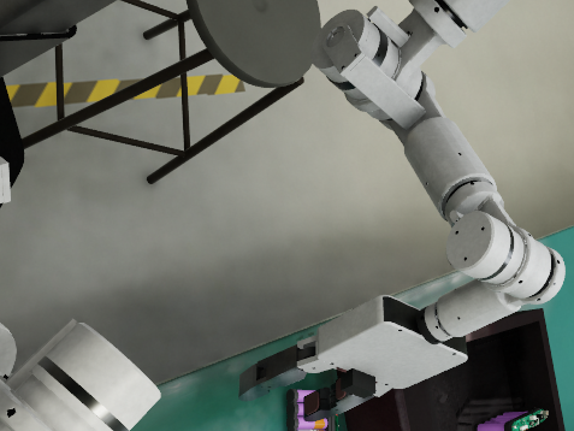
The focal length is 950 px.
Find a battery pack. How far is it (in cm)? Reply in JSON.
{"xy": [512, 419], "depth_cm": 172.0}
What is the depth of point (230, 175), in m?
2.41
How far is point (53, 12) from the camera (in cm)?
112.6
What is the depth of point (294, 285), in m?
2.53
